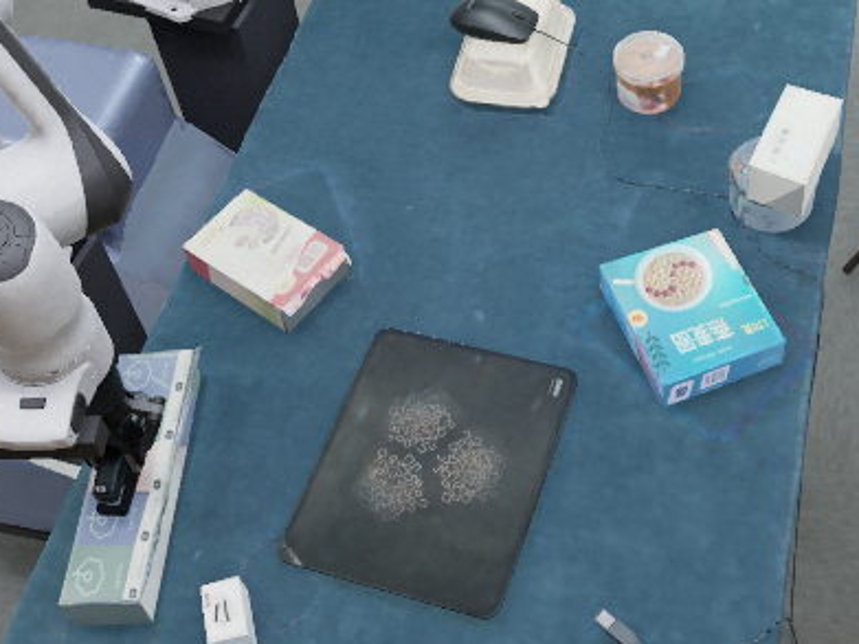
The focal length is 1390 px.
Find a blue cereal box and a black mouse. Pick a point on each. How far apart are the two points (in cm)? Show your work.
Blue cereal box: at (657, 293), depth ≈ 147.0 cm
Black mouse: at (475, 18), depth ≈ 168.0 cm
Offset in the image plane ≈ 37.9 cm
Depth offset = 168.0 - 147.0 = 21.0 cm
Distance = sqrt(offset in the image plane^2 + depth offset^2) = sqrt(37.9^2 + 21.0^2) = 43.3 cm
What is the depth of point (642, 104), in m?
1.682
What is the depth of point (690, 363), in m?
1.412
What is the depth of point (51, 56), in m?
1.759
